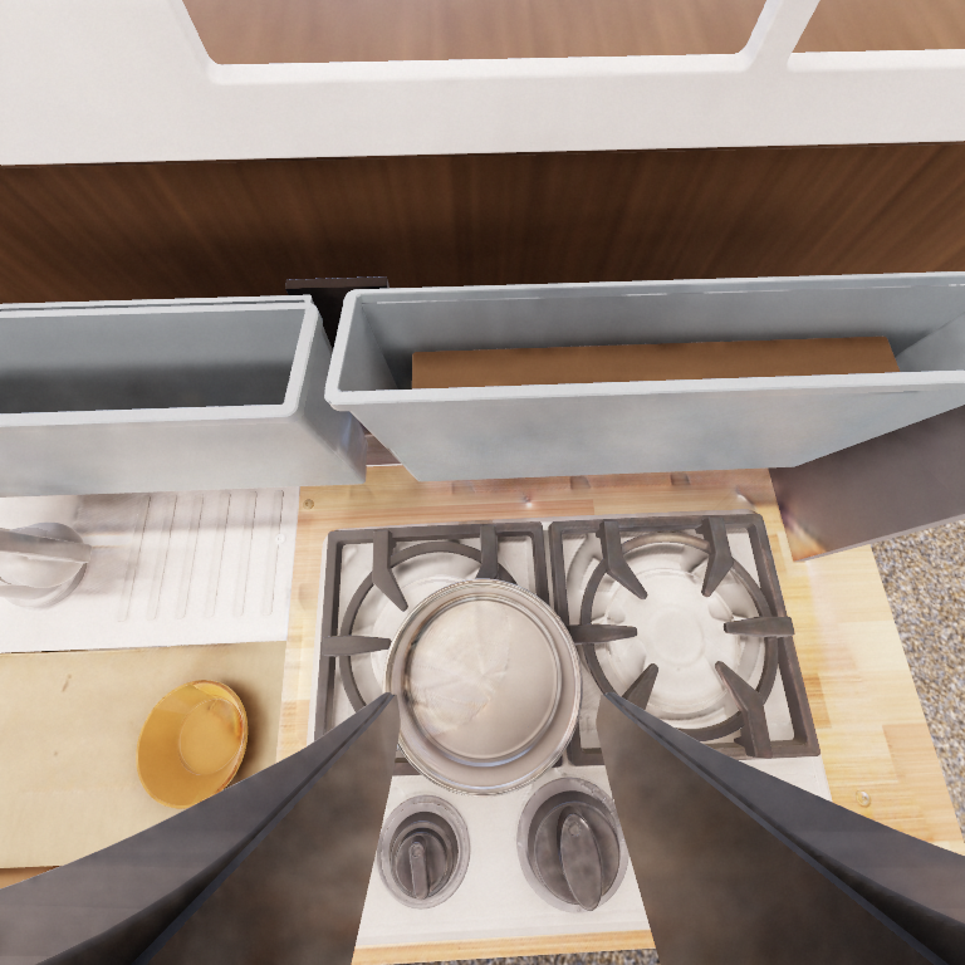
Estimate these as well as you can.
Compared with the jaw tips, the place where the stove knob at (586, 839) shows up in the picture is lower.
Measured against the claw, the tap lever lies left.
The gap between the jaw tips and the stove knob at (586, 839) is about 17.6 cm.
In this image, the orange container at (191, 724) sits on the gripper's left.
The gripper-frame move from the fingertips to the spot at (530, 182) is 2.6 cm to the right, 12.1 cm up and 26.3 cm forward.
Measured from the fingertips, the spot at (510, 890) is 20.4 cm away.
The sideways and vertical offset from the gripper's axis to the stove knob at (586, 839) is 4.7 cm to the right and 16.5 cm down.
